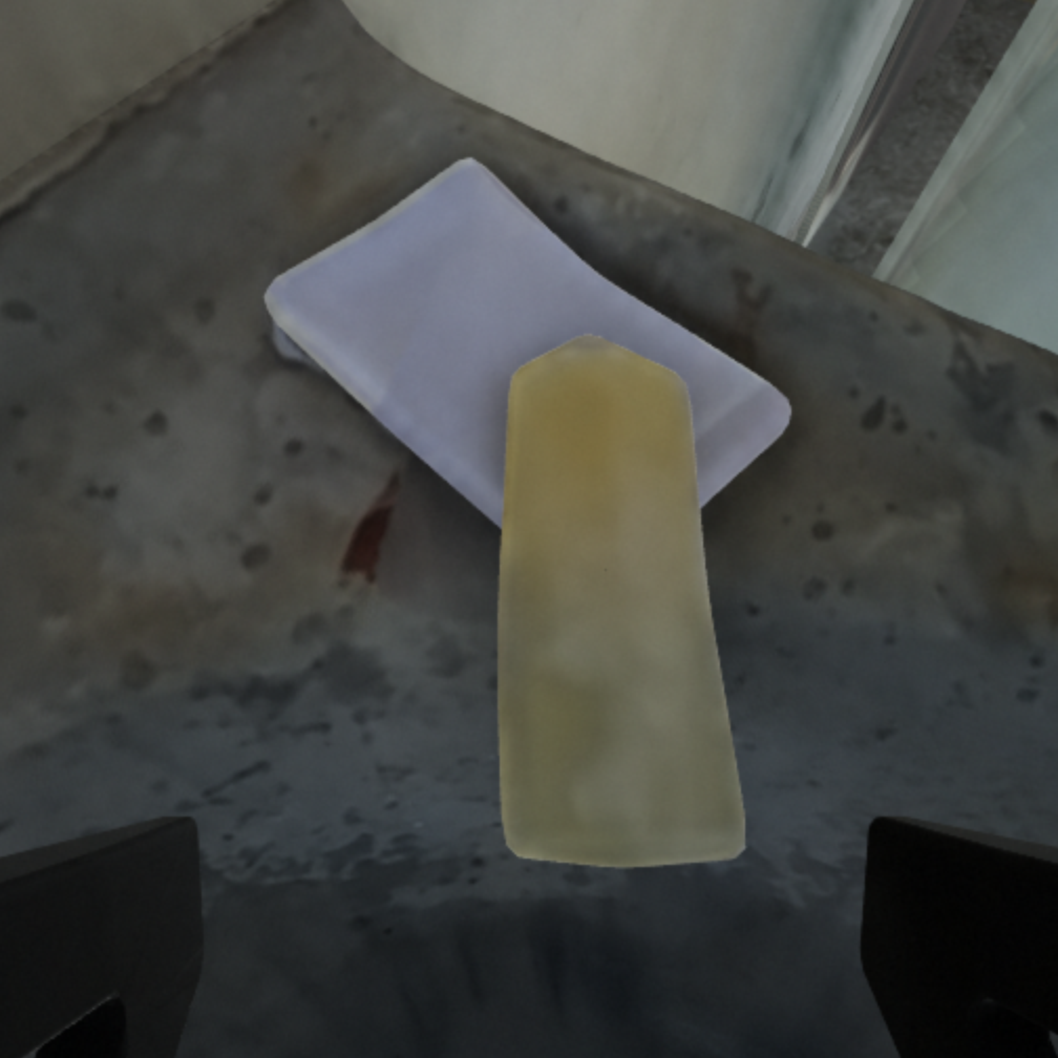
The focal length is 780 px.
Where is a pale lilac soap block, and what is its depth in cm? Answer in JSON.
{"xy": [425, 269], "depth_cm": 17.2}
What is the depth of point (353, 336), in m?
0.16
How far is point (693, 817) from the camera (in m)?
0.12
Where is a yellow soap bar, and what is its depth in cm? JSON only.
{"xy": [609, 779], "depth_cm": 11.9}
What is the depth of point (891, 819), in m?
0.06
